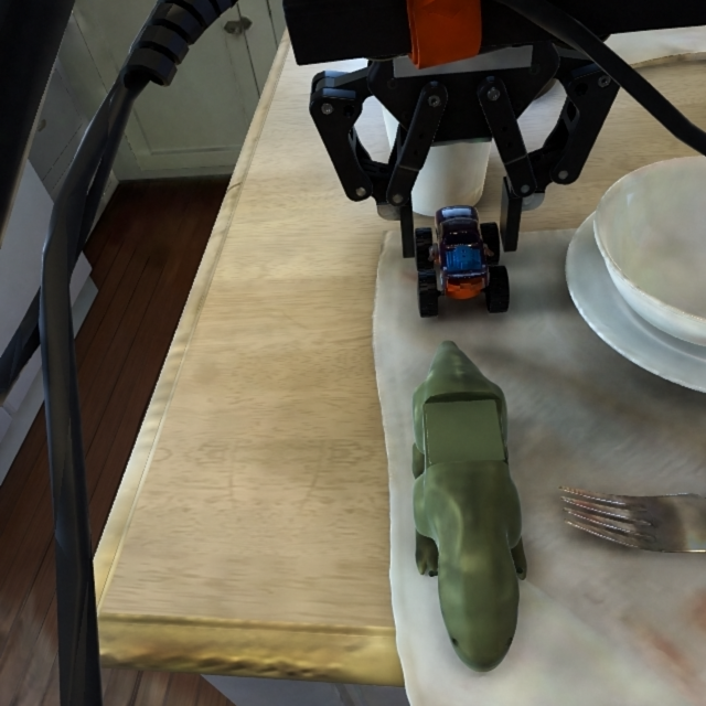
Input: If you stretched a string from the toy truck located at (x=479, y=245) straight to the green toy animal located at (x=448, y=435), how long would it be? (Unit: millimetres)
Output: 133
Input: Who is nearer to the camera, the green toy animal located at (x=448, y=435) or the spot at (x=138, y=99)?
Output: green toy animal located at (x=448, y=435)
Input: Verify: the silver fork located at (x=669, y=519) has smaller depth from the camera than the toy truck located at (x=479, y=245). (Y/N)
Output: Y
Input: Verify: the spot at (x=546, y=309) has smaller depth from the camera than the spot at (x=500, y=565). (Y/N)
Output: N
Input: The spot at (x=102, y=460) farther than the spot at (x=676, y=292) by? (Unit: millimetres)
Output: 1080
Input: What's the camera's distance to the spot at (x=494, y=580)? (Unit: millimetres)
Output: 223
